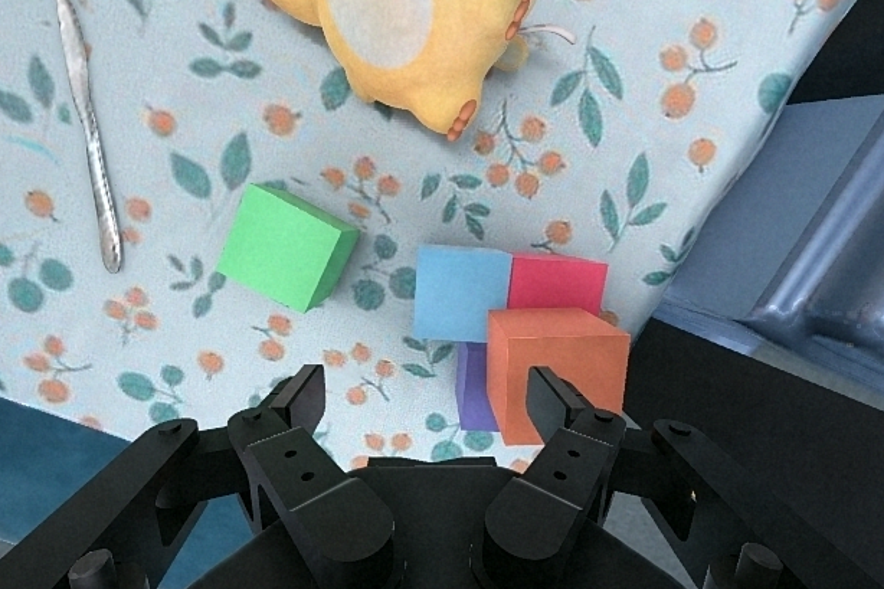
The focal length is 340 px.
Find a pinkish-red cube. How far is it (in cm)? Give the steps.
Position in the image: (575, 287)
Edge pixels: (509, 279), (603, 288)
Apparent size = √((603 − 509)² + (288 − 279)²) = 94 px
Physical size ≈ 7.1 cm
Depth = focal length × physical size ÷ apparent size = 340 × 7.1 ÷ 94 = 25.7 cm
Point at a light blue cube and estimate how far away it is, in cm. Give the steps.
Position in the image: (474, 274)
Edge pixels: (458, 341), (465, 246)
Apparent size = √((465 − 458)² + (341 − 246)²) = 95 px
Physical size ≈ 7.4 cm
Depth = focal length × physical size ÷ apparent size = 340 × 7.4 ÷ 95 = 26.5 cm
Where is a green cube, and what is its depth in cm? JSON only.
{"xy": [285, 229], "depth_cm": 24.5}
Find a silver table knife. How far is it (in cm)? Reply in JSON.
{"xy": [74, 58], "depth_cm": 27.9}
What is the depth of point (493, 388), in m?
0.247
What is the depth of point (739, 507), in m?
0.068
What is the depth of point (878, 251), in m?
0.331
